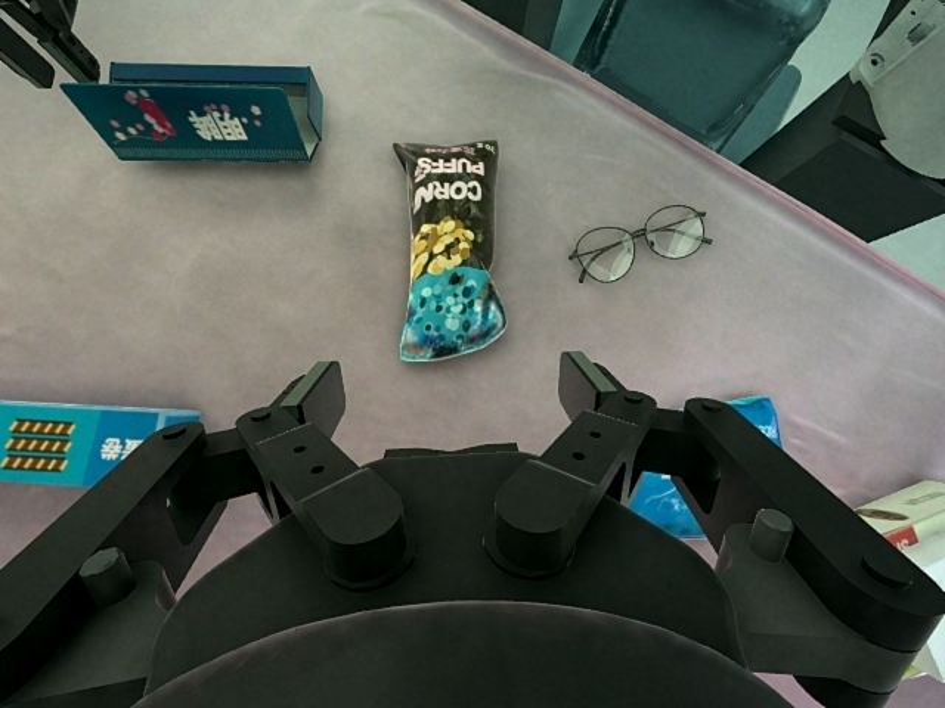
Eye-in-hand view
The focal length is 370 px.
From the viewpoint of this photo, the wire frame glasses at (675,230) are 34 cm away.
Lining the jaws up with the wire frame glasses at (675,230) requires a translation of 21 cm right and 4 cm up.
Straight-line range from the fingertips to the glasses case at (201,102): 30 cm.
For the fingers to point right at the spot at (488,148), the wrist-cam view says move up.
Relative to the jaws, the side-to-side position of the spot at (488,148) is 3 cm right.
